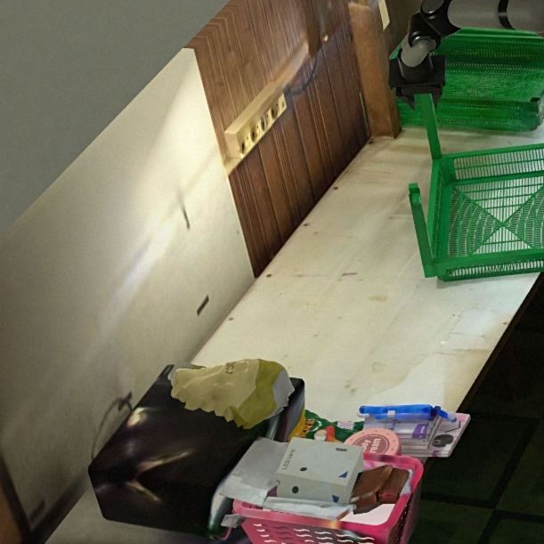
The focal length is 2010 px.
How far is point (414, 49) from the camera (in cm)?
351.0
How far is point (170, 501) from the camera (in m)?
3.04
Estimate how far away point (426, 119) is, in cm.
377.9
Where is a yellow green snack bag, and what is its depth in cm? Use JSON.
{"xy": [260, 397], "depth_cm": 309.8}
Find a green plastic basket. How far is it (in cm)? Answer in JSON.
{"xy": [438, 224], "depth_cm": 369.0}
